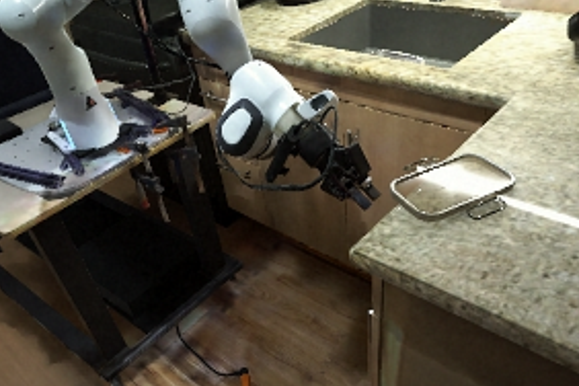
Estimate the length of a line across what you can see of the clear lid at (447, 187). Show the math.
True size ≈ 19.6 cm
Edge pixels: (390, 190), (515, 184)
Size in pixels = √((515 - 390)² + (190 - 184)²) = 125 px
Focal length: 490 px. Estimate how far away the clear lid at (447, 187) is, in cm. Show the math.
Depth = focal length × true size / size in pixels = 490 × 19.6 / 125 = 76.8 cm
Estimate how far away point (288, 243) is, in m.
2.093
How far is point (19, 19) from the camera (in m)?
1.008
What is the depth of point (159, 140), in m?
1.333
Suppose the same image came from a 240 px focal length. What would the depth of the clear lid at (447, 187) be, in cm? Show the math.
Depth = focal length × true size / size in pixels = 240 × 19.6 / 125 = 37.6 cm
